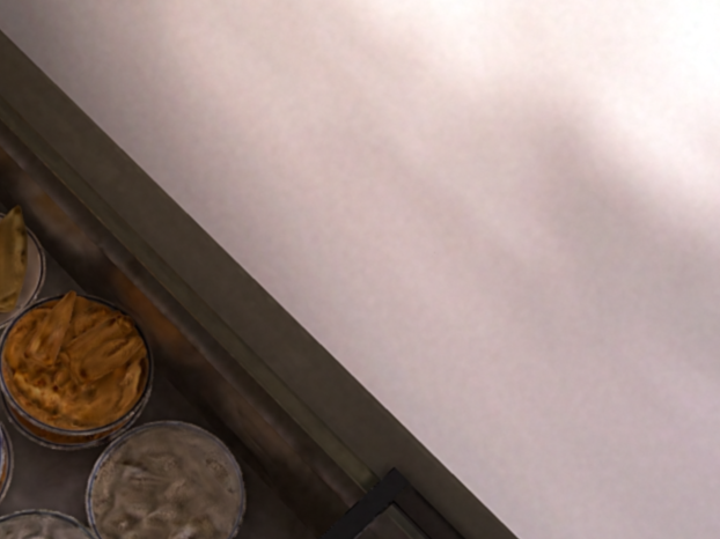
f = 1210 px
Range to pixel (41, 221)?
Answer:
Approximately 116.0 cm.
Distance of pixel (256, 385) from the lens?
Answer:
Approximately 102.6 cm.
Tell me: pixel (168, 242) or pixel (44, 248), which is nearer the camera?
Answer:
Pixel (168, 242).
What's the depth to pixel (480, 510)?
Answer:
Approximately 93.7 cm.
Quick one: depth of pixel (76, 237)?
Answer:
Approximately 110.1 cm.
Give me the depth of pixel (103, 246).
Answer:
Approximately 107.2 cm.
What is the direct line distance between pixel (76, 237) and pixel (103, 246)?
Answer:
Approximately 4.4 cm.
